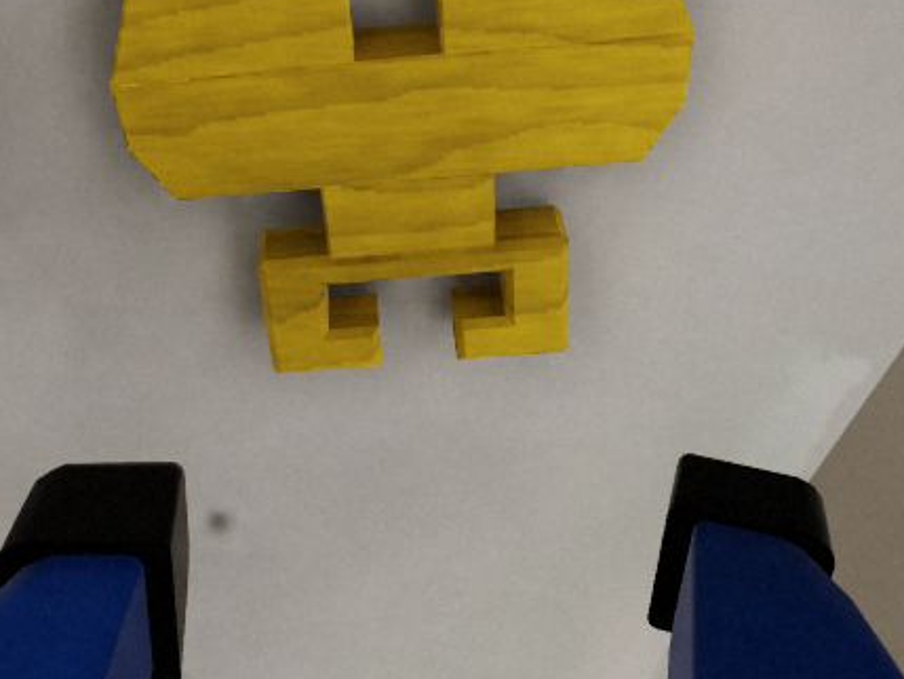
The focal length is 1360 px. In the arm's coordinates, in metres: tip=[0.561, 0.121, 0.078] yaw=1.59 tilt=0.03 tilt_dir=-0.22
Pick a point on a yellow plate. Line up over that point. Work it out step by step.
Yellow plate: at (249, 104)
Where the gripper would land: (343, 255)
Gap right in the image: about -0.009 m
Gap up in the image: about 0.021 m
Image right, in the arm's axes = (cos(yaw), sin(yaw)) = (cos(1.59), sin(1.59)) = (-0.019, 1.000)
Image up, in the arm's axes = (-sin(yaw), cos(yaw)) = (-1.000, -0.019)
Move = gap right * image right + gap up * image up = -0.009 * (-0.019, 1.000) + 0.021 * (-1.000, -0.019) = (-0.021, -0.009) m
Target = tip + move = (0.561, 0.121) + (-0.021, -0.009) = (0.540, 0.112) m
Distance to move = sqrt((-0.021)^2 + (-0.009)^2) = 0.023 m
Lined up before moving (within 0.02 m)? 0.023 >= 0.02, so no
